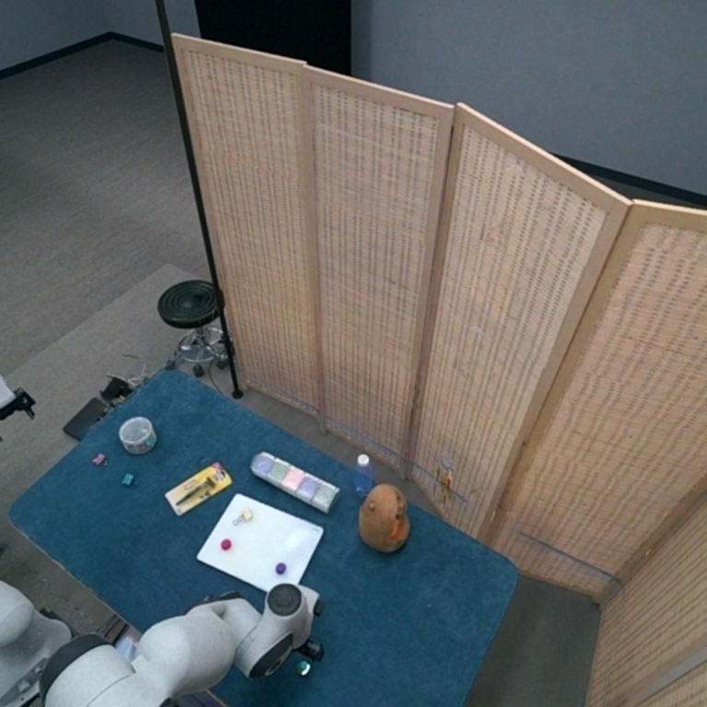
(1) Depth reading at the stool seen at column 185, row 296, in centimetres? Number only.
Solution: 284
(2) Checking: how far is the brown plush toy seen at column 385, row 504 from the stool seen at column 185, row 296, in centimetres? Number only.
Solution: 181
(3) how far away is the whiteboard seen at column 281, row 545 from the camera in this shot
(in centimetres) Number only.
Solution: 159
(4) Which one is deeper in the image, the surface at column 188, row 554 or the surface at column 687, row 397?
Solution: surface at column 188, row 554
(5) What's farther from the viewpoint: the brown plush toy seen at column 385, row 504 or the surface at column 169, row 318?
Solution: surface at column 169, row 318
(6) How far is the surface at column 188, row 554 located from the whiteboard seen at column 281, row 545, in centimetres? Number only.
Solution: 26
